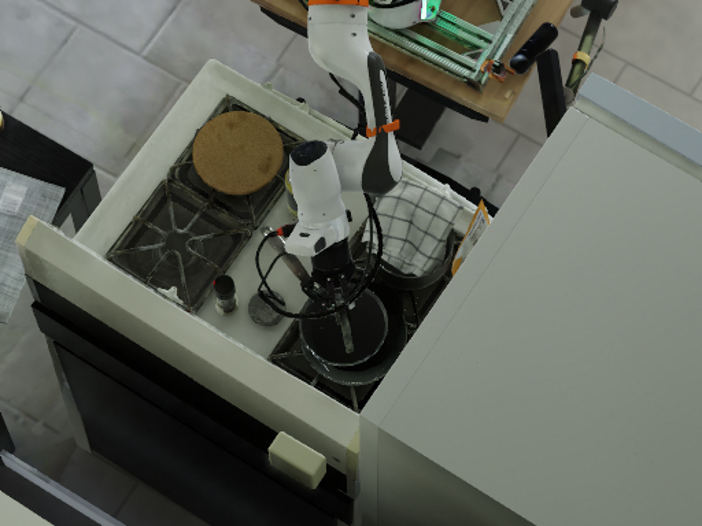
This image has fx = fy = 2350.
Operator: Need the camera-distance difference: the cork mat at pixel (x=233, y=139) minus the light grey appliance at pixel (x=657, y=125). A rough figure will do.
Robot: Approximately 0.6 m
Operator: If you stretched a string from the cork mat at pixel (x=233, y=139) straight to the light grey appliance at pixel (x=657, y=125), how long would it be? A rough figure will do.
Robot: Approximately 1.0 m
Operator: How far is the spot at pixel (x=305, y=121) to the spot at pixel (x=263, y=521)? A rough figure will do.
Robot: Approximately 0.9 m
